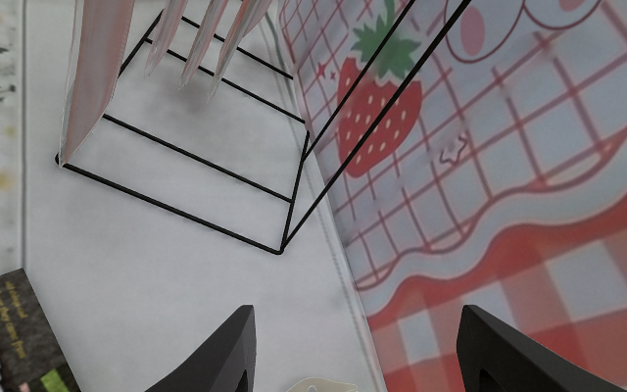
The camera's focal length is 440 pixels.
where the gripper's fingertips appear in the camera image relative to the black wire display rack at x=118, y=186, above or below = below
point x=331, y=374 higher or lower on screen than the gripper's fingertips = lower
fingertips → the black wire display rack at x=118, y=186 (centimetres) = 32.7
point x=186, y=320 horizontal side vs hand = left
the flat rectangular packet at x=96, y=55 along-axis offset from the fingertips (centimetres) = 20.2
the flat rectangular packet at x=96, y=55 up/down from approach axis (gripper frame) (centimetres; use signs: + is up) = +3.5
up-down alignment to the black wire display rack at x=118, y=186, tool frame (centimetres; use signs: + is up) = -8.2
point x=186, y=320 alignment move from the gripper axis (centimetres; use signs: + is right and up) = -11.2, -16.9
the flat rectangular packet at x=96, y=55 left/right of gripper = left
